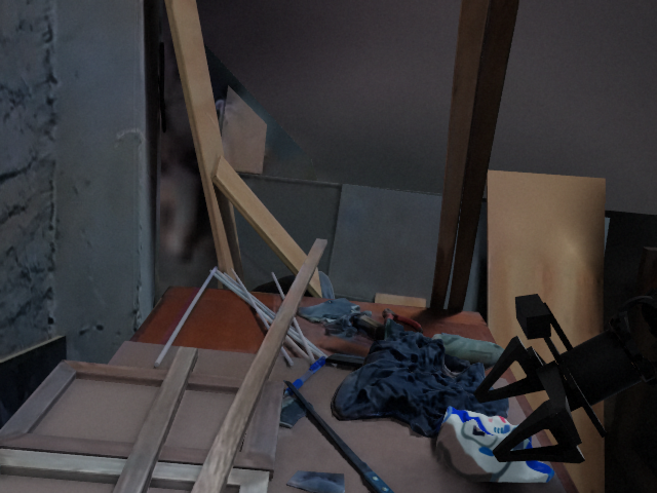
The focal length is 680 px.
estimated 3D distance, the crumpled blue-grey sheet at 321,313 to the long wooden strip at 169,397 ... 44.5 cm
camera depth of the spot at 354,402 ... 88.7 cm
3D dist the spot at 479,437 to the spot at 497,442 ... 2.2 cm
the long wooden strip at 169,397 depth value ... 83.4 cm
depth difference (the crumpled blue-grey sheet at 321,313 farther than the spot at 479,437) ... 46.2 cm
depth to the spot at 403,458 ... 80.4 cm
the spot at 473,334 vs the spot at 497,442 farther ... the spot at 473,334
